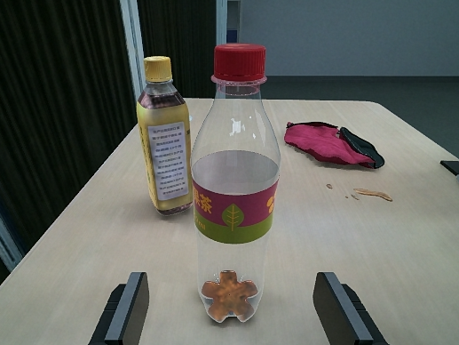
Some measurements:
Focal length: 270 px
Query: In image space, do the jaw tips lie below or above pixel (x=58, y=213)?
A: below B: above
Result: A: below
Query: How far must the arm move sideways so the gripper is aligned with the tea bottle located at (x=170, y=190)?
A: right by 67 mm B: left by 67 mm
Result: B: left by 67 mm
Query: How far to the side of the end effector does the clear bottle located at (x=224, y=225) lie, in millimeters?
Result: left by 2 mm
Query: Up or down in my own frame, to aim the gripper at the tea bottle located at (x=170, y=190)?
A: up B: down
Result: B: down
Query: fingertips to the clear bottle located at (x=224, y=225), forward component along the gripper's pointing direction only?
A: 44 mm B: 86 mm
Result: A: 44 mm
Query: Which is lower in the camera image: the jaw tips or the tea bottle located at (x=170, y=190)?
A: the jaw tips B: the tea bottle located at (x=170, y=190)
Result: A: the jaw tips
